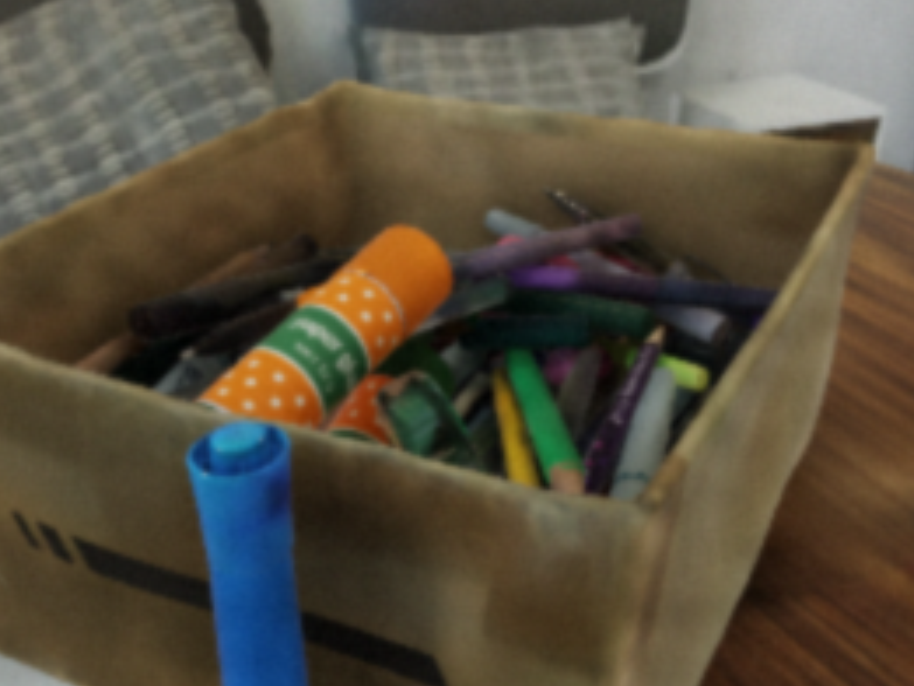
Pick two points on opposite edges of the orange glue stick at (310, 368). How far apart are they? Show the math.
Actual span ≈ 2.6 cm
Endpoints: (275, 329), (341, 402)
Span in pixels = √((341 − 275)² + (402 − 329)²) = 98 px
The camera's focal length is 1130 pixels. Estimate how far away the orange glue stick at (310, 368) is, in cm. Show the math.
Distance from the camera = focal length × actual span ÷ span in pixels = 1130 × 2.6 ÷ 98 = 30.0 cm
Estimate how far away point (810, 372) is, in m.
0.338
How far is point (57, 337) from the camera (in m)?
0.337
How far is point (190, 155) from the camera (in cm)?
37.0
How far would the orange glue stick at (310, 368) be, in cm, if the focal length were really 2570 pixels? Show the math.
Distance from the camera = focal length × actual span ÷ span in pixels = 2570 × 2.6 ÷ 98 = 68.2 cm
